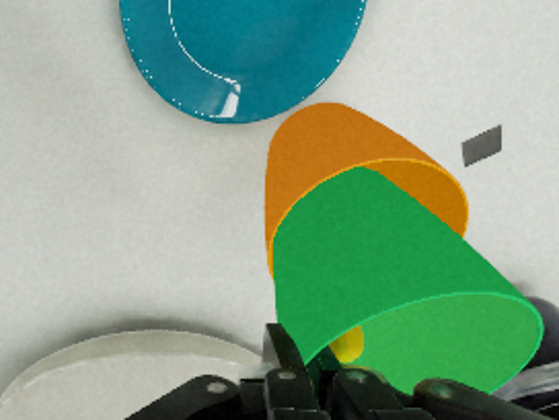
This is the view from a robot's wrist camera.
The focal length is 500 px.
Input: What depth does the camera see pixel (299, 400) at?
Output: About 11.1 centimeters.
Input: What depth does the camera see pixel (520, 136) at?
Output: About 30.1 centimeters.
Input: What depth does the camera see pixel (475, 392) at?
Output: About 12.4 centimeters.
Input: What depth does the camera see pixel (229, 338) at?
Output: About 35.1 centimeters.
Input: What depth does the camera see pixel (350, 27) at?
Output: About 23.0 centimeters.
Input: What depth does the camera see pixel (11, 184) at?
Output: About 24.0 centimeters.
